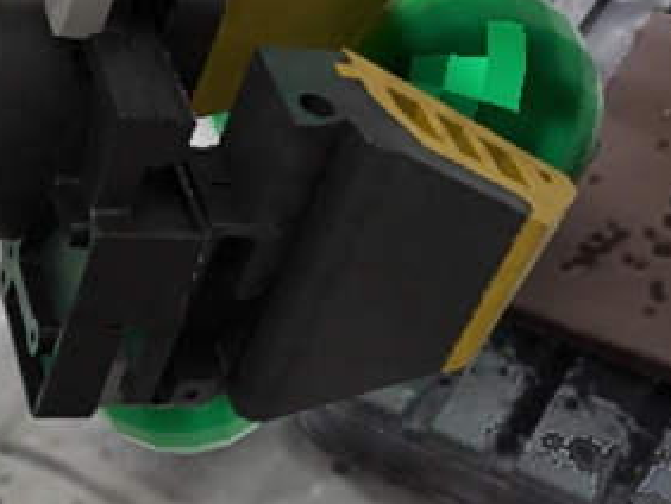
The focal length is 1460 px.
How much distance separates the camera from the spot at pixel <360, 364>? A rough figure will do. -> 0.25 m.
Compare the depth of the spot at pixel <217, 82> and the spot at pixel <320, 229>; which is closer to the camera? -> The spot at pixel <320, 229>.
The spot at pixel <217, 82> to the spot at pixel <505, 22>, how far? A rough figure will do. -> 0.06 m.
Report the point-to-point distance between the spot at pixel <360, 364> and the spot at pixel <320, 229>. A rough figure will do. -> 0.03 m.
What's the range from the camera to the spot at pixel <505, 22>? A rough figure will do. -> 0.27 m.
distance camera the spot at pixel <427, 336>
A rough figure will do. -> 0.25 m.
From the camera, how far is the spot at pixel <286, 234>? A rough figure will do. -> 0.23 m.
Guess how far the spot at pixel <362, 274> is from the lens. A rough figure will do. -> 0.23 m.
